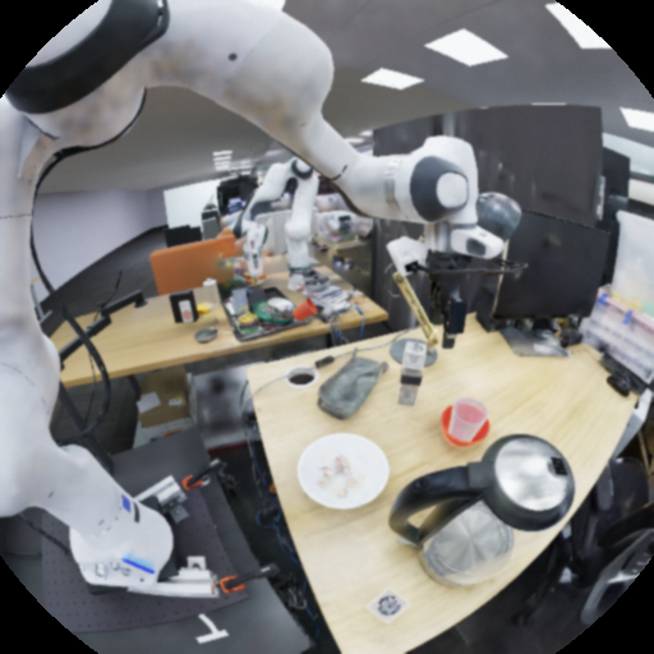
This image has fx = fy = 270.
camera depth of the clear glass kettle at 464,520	21.7 cm
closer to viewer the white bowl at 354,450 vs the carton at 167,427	The white bowl
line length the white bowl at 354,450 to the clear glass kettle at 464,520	28.8 cm
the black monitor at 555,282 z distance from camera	66.3 cm
